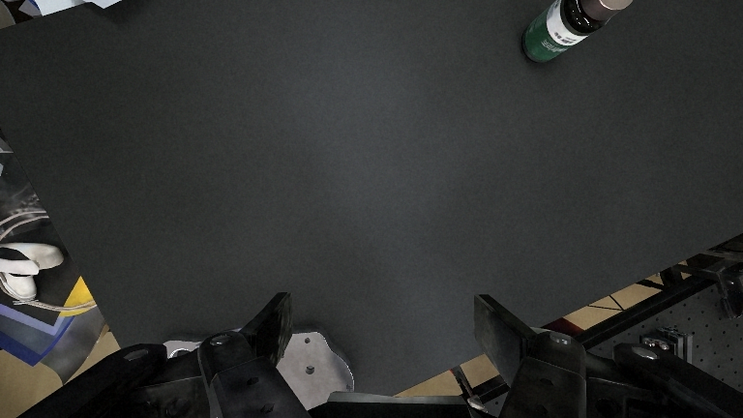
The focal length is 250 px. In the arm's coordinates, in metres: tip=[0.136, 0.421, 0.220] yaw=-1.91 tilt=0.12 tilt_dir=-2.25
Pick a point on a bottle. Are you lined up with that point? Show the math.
Bottle: pixel (539, 44)
Going straight down, the gripper lands at: (356, 228)
Gap right in the image ≈ 0.264 m
Gap up in the image ≈ 0.271 m
Image right, in the arm's axes = (cos(yaw), sin(yaw)) = (cos(-1.91), sin(-1.91)) = (-0.333, -0.943)
Image up, in the arm's axes = (-sin(yaw), cos(yaw)) = (0.943, -0.333)
Move = gap right * image right + gap up * image up = 0.264 * (-0.333, -0.943) + 0.271 * (0.943, -0.333) = (0.168, -0.339) m
New position = tip + move = (0.136, 0.421) + (0.168, -0.339) = (0.304, 0.082) m
Distance to move = sqrt(0.168^2 + (-0.339)^2) = 0.378 m
Lined up (within 0.02 m)? 0.378 >= 0.02, so no
